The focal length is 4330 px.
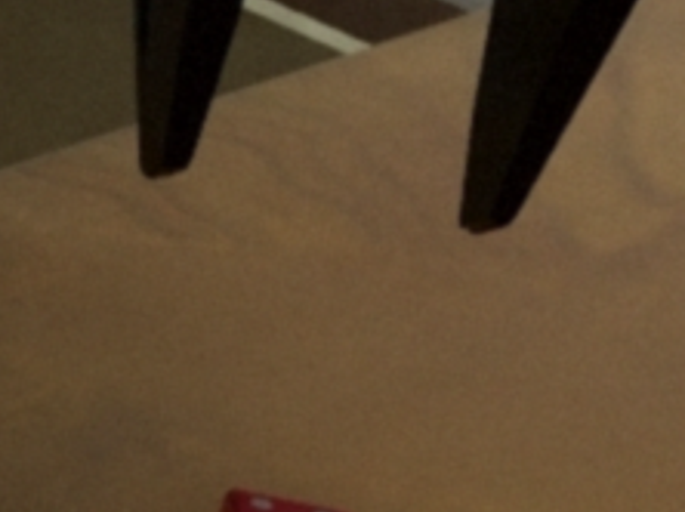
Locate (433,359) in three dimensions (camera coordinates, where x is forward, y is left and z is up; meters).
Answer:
(0.596, -0.013, -0.014)

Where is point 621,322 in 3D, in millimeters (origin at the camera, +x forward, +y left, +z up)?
(629, -41, -10)

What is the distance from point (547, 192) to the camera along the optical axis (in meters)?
0.672

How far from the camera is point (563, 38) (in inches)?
18.90

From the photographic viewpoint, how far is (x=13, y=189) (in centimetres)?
61.1

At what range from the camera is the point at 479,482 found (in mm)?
561

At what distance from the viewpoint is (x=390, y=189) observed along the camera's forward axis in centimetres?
65.4

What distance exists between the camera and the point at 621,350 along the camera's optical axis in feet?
2.031

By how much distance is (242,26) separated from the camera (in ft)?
3.113

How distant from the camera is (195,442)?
549 mm

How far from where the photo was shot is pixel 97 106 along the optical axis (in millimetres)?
971
